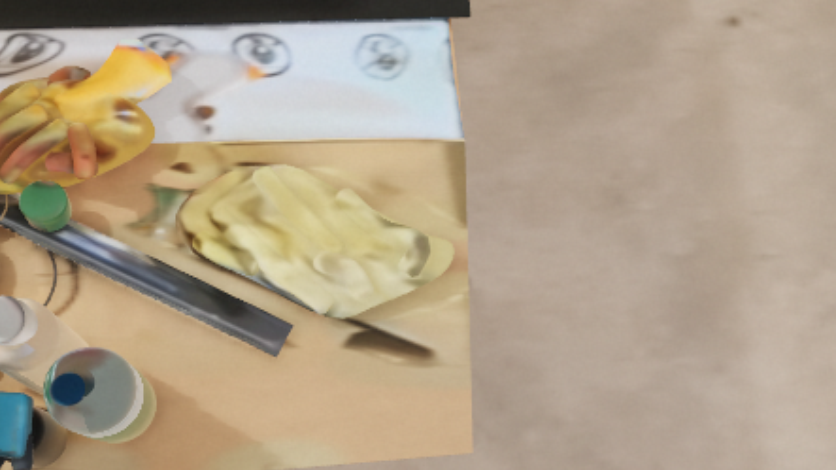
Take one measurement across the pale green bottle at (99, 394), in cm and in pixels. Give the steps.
Real size ~ 7.4 cm
Edge pixels: (80, 433), (120, 354)
Apparent size = sqrt((120 - 80)**2 + (433 - 354)**2) = 89 px
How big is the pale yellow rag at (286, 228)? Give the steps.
Real size ~ 26.1 cm
Edge pixels: (198, 186), (414, 290)
Apparent size = sqrt((414 - 198)**2 + (290 - 186)**2) = 240 px
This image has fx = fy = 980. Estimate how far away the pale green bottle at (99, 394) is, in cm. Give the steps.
Distance = focal length * real size / apparent size = 980 * 7.4 / 89 = 81.5 cm
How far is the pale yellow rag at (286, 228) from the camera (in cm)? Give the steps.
Distance = focal length * real size / apparent size = 980 * 26.1 / 240 = 106.6 cm
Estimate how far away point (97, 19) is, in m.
1.13
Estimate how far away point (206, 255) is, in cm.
105.4
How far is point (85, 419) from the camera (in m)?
0.83
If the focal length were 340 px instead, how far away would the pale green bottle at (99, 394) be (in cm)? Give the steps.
Distance = focal length * real size / apparent size = 340 * 7.4 / 89 = 28.3 cm
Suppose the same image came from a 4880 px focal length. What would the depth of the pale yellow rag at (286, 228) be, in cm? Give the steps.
Distance = focal length * real size / apparent size = 4880 * 26.1 / 240 = 530.7 cm
